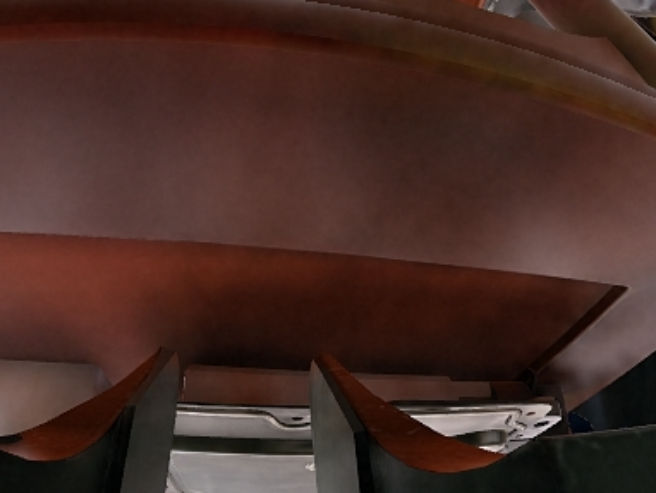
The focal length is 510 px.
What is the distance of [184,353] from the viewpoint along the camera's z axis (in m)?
0.18

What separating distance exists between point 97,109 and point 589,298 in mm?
165

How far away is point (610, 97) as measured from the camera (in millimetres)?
98

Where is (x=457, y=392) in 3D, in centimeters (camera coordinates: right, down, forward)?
(5.3, 5.6, 19.2)

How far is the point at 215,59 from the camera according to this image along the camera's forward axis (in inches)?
3.22

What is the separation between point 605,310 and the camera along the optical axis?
0.543 feet

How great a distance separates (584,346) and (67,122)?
0.637ft

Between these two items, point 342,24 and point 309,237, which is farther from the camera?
point 309,237

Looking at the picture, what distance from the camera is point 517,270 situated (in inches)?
5.52

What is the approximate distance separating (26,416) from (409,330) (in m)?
0.15

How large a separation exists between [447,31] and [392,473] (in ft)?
0.27

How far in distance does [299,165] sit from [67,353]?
129 millimetres

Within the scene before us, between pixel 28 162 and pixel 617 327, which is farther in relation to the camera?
pixel 617 327

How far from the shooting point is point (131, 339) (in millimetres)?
166

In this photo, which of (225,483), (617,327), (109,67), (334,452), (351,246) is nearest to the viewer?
(109,67)

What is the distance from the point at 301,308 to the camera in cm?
15.7

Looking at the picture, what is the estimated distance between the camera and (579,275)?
145 mm

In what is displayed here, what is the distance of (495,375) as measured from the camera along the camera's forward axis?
0.704 feet

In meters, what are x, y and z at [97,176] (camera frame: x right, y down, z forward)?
(-0.048, -0.016, 0.099)

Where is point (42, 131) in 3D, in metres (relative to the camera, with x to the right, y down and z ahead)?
(-0.055, -0.024, 0.087)

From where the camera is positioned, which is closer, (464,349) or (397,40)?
(397,40)

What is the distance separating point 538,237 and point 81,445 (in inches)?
4.61

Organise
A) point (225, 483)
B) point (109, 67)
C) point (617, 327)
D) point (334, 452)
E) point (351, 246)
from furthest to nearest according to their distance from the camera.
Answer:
point (225, 483) → point (617, 327) → point (351, 246) → point (334, 452) → point (109, 67)
